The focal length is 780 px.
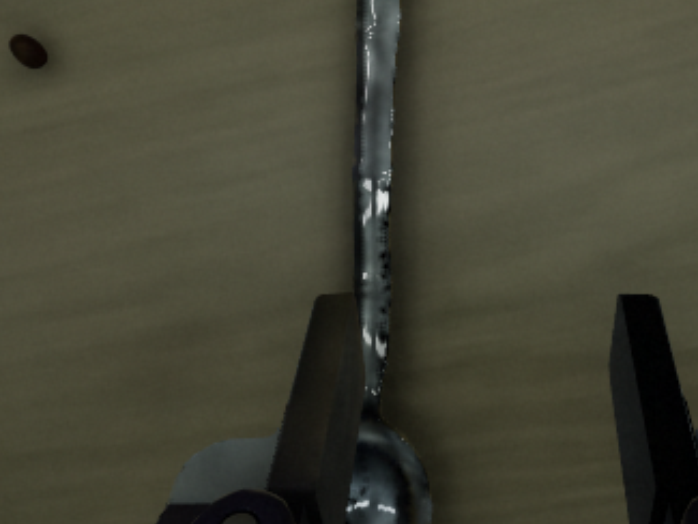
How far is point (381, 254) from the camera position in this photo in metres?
0.184

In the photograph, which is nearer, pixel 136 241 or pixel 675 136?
pixel 675 136

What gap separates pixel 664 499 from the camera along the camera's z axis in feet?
0.302

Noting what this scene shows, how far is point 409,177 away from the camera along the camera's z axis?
0.187m

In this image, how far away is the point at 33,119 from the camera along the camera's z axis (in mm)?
199

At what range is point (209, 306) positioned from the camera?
203 millimetres

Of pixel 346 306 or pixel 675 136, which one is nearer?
pixel 346 306

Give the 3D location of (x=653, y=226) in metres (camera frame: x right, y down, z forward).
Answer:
(0.073, -0.008, 0.179)

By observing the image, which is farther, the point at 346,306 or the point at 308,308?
the point at 308,308

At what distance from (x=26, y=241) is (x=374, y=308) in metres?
0.087

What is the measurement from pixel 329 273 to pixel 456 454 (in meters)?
0.057

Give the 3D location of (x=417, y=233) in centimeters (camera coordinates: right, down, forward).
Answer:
(1.7, -0.7, 19.0)

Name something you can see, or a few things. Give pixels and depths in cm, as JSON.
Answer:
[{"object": "silver spoon", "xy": [398, 471], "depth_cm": 20.1}]

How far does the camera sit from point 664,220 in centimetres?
17.8

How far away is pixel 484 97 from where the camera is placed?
7.05 inches

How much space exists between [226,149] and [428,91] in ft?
0.164

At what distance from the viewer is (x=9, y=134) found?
7.91 inches
